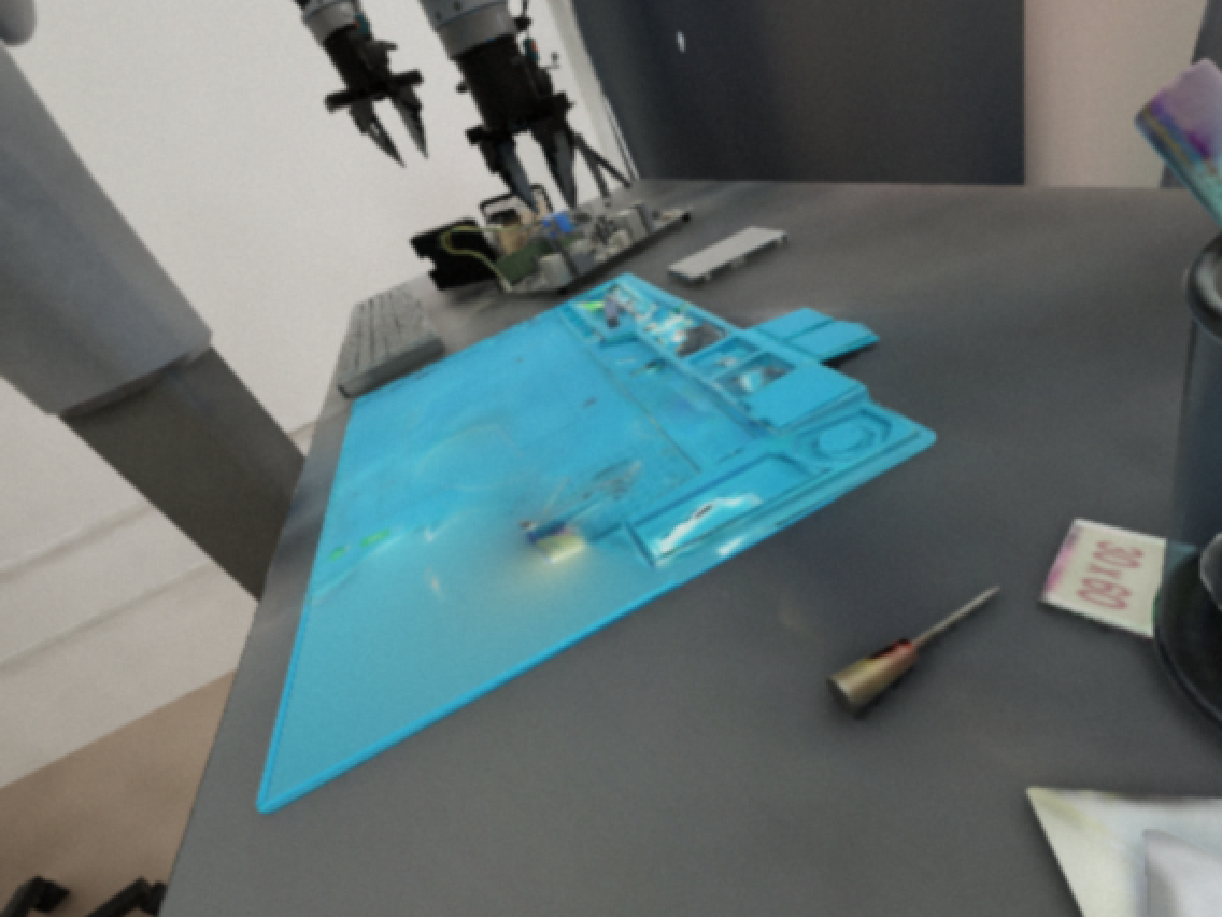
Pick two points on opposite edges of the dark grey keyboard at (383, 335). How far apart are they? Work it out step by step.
Actual span: about 10.8 cm
Edges: (342, 356), (426, 314)
Apparent span = sqrt((426 - 342)^2 + (356 - 314)^2) = 94 px
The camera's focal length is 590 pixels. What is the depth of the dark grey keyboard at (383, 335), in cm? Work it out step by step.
Depth = focal length * actual span / apparent span = 590 * 10.8 / 94 = 67.8 cm
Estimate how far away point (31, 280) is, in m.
0.453
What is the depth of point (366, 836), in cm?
19.1
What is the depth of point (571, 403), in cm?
40.8
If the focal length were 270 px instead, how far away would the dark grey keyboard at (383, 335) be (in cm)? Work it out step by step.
Depth = focal length * actual span / apparent span = 270 * 10.8 / 94 = 31.0 cm
